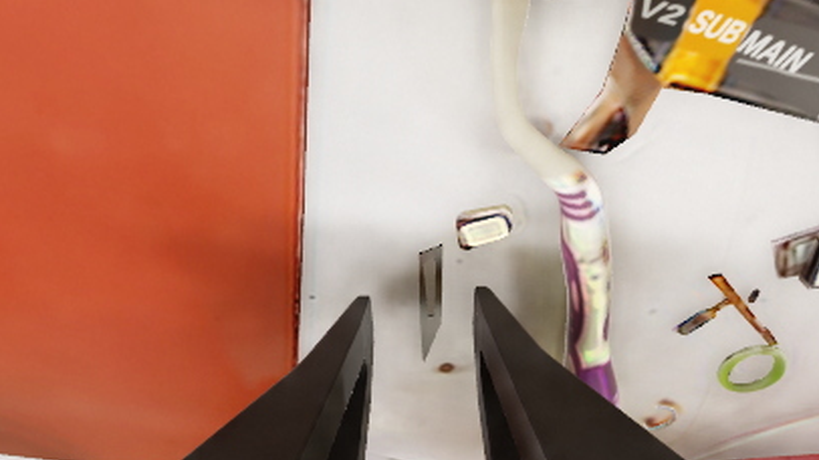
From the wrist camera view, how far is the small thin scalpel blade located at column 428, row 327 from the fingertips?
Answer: Roughly 1.6 cm.
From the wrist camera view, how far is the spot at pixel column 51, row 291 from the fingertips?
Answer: Roughly 9.7 cm.
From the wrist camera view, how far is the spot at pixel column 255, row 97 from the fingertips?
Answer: Roughly 6.0 cm.
